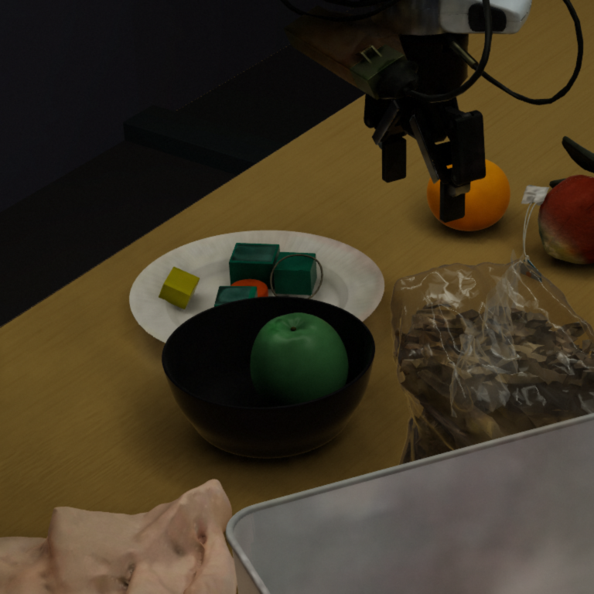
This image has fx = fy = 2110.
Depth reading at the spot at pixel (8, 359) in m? ~1.82 metres.
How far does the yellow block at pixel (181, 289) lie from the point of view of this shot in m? ~1.87 metres.
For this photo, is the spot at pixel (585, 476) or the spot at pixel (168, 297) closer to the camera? The spot at pixel (585, 476).
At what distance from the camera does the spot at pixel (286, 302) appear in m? ~1.76 metres.
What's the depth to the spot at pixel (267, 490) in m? ~1.64 metres.
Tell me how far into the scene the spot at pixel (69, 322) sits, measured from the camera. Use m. ~1.87 metres.
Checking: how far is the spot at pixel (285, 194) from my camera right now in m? ~2.06 metres.
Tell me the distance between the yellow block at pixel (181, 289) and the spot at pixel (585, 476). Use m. ~0.54 metres.
